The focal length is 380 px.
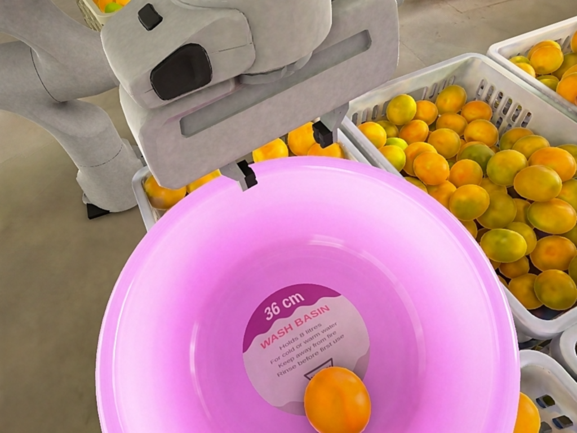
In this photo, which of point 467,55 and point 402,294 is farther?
point 467,55

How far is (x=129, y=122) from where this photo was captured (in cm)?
23.1

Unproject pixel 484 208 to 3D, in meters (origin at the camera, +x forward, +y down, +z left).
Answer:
(0.583, -0.013, -0.301)

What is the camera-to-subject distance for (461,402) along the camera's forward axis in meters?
0.33

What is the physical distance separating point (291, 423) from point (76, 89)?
64.5 cm

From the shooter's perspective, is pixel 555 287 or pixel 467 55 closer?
pixel 555 287

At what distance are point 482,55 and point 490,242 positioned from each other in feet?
1.39

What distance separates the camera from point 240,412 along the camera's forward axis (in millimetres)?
397

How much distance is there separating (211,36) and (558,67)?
0.85 metres

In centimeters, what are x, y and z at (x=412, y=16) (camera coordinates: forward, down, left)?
(140.4, -74.1, -45.9)

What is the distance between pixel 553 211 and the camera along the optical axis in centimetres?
56.3

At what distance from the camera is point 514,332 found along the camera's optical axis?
301 mm

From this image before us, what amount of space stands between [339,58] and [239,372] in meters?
0.33

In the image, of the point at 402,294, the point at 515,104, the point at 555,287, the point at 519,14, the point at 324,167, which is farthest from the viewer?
the point at 519,14

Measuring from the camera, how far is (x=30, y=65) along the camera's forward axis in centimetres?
63.4

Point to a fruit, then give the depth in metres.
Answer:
(557,214), 0.561 metres

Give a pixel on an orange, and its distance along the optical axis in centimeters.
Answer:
(349, 402), 34.1 centimeters

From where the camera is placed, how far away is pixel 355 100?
2.297 ft

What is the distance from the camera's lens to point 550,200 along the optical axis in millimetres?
575
